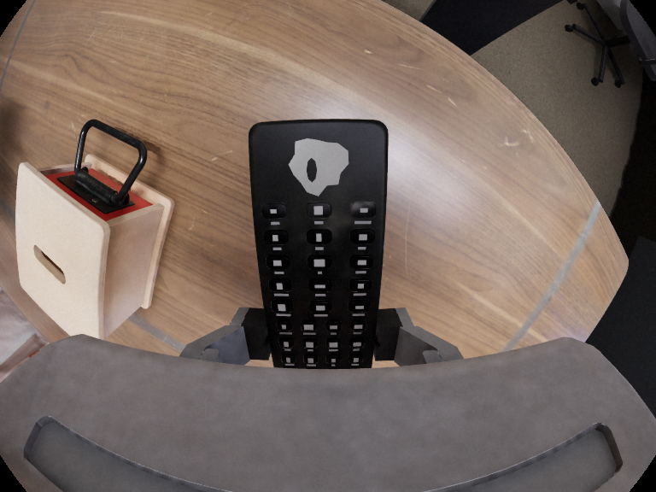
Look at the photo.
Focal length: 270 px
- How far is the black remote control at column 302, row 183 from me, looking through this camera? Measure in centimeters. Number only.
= 8.5
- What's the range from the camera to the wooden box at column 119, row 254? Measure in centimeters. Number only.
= 18.3
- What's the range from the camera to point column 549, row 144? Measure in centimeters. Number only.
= 22.2
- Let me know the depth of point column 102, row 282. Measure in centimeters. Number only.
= 15.9
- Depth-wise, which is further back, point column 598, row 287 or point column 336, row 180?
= point column 598, row 287
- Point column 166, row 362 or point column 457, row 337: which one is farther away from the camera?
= point column 457, row 337
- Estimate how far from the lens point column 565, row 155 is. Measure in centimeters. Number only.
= 22.4
